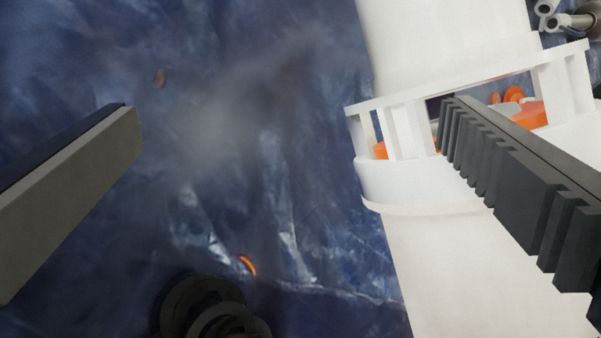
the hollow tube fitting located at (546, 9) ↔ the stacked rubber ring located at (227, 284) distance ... 677 mm.
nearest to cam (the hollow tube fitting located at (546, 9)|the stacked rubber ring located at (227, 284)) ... The stacked rubber ring.
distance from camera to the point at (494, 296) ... 118 mm.
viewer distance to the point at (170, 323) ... 324 mm.
